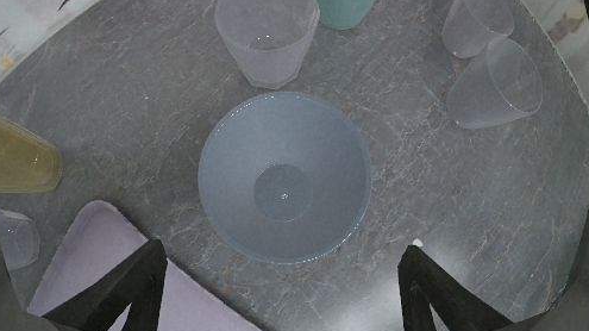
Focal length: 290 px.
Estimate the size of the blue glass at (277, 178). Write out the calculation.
Physical size ~ 8.3 cm
Endpoints: (197, 178), (372, 178)
Size in pixels = 372 - 197 = 175 px
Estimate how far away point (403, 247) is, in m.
0.26
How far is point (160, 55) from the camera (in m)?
0.31
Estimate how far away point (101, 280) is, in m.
0.07
